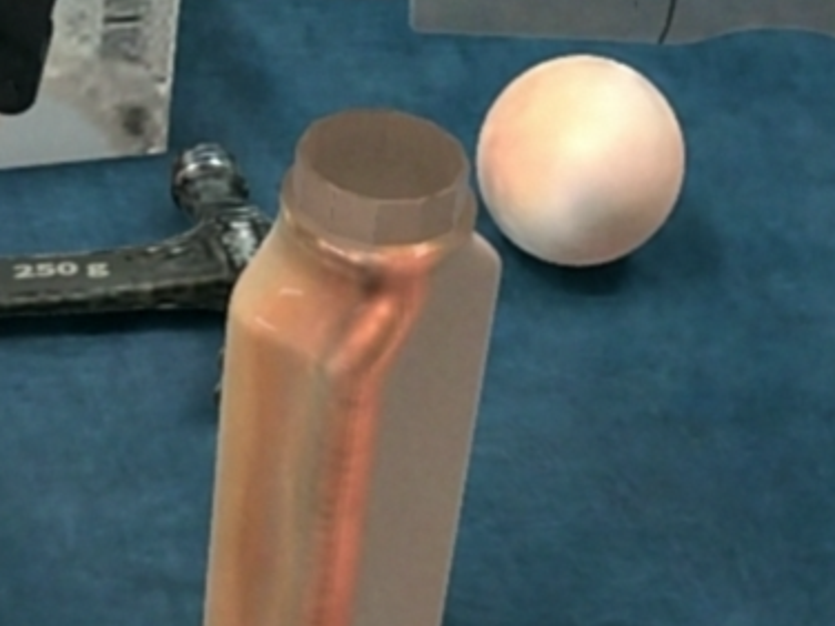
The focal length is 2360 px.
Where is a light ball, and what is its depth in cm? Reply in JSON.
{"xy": [542, 160], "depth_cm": 69.3}
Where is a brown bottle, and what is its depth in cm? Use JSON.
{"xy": [394, 218], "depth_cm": 47.1}
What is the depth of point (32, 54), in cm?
46.0
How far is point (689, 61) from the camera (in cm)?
83.7
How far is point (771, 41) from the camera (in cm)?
85.7
